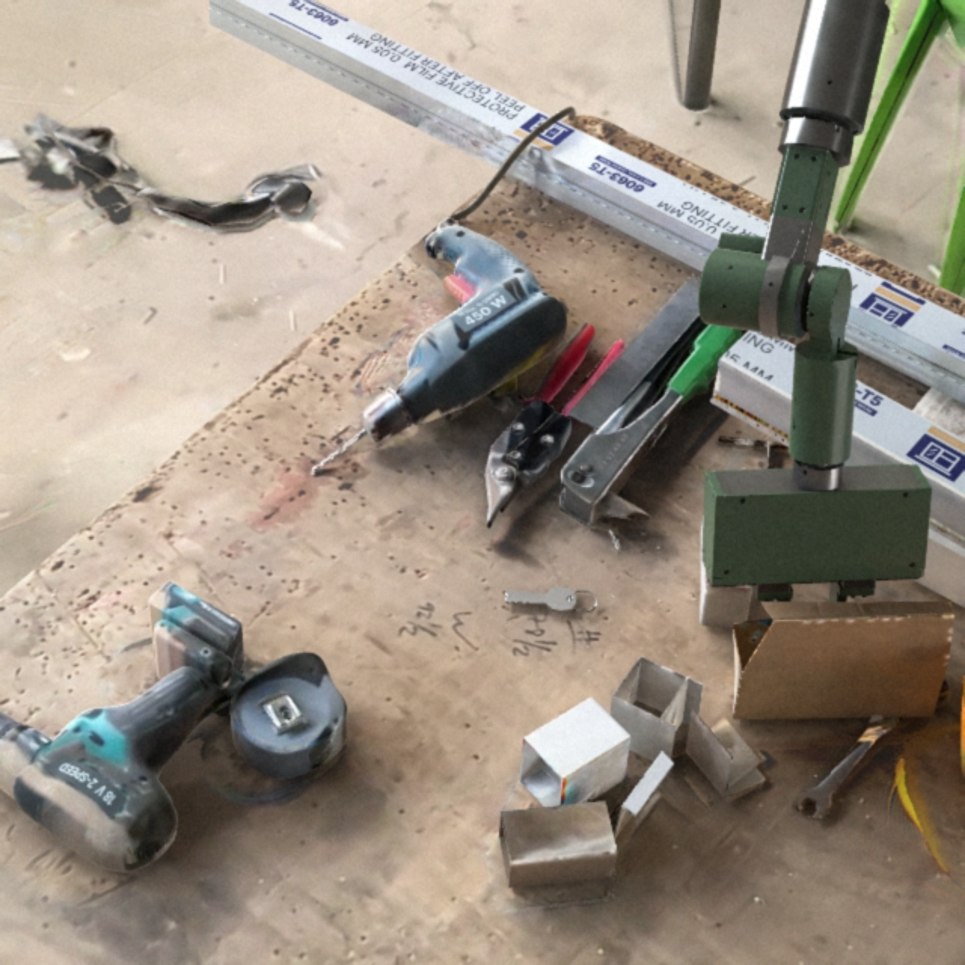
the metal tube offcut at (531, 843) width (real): 0.05 m
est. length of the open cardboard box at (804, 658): 0.16 m
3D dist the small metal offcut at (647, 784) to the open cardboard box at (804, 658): 0.15 m
